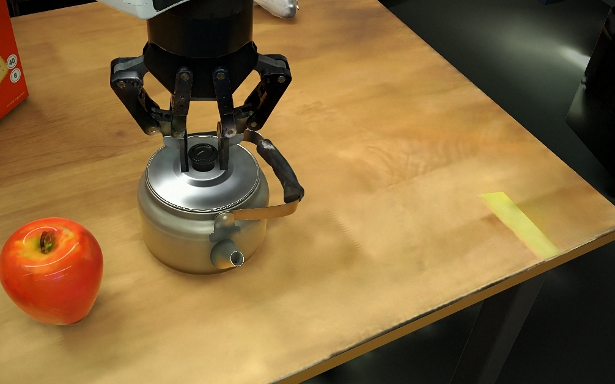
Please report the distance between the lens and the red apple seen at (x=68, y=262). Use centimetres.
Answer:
53.5
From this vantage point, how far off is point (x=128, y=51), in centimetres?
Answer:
87.5
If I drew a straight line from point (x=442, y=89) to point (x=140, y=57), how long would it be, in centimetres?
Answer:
43.7
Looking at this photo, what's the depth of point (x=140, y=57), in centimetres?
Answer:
54.4
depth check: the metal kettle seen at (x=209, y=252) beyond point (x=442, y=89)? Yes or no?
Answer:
no
